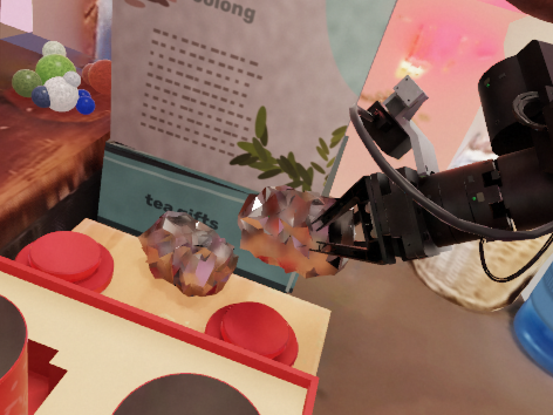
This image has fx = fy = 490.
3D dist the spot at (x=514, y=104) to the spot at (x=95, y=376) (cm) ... 36.1
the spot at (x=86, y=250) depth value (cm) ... 50.4
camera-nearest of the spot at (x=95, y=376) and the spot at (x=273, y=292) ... spot at (x=95, y=376)
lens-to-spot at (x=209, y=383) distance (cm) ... 31.9
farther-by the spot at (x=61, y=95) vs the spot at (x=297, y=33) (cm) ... 17.6
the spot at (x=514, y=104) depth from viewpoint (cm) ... 32.6
